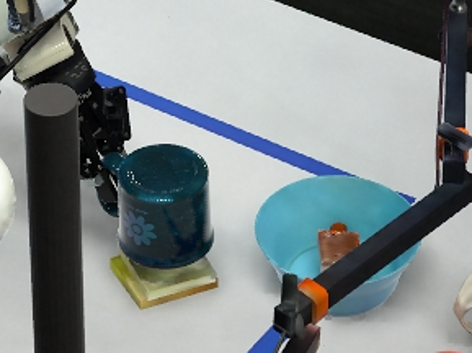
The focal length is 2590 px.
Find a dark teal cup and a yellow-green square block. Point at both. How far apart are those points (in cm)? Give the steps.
Dark teal cup: pixel (169, 214), depth ~ 269.8 cm
Yellow-green square block: pixel (128, 283), depth ~ 278.3 cm
Gap in the image plane ~ 9.0 cm
Depth gap = 278.3 - 269.8 = 8.5 cm
Straight-line distance = sqrt(gap in the image plane**2 + depth gap**2) = sqrt(9.0**2 + 8.5**2) = 12.4 cm
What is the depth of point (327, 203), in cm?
282.8
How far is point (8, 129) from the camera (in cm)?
302.7
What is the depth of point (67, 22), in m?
2.708
